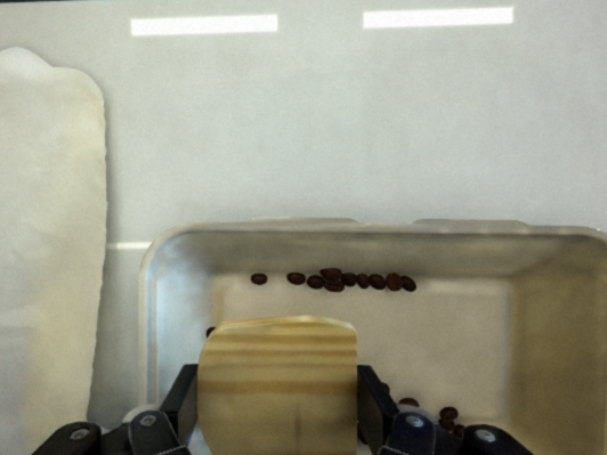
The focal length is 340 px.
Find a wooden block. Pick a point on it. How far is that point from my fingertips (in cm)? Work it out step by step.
Where the fingertips would meet: at (275, 378), depth ≈ 15.6 cm
Wooden block: at (296, 366), depth ≈ 14.1 cm
Ahead = object depth − fingertip depth = 14.1 − 15.6 = -1.5 cm
Right of the fingertips ≈ 0.8 cm
Down from the fingertips ≈ -1.2 cm
Total distance = √(ahead² + right² + down²) = √((-1.5)² + 0.8² + (-1.2)²) = 2.1 cm
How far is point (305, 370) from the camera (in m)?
0.141
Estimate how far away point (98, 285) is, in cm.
19.0
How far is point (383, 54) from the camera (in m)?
0.199
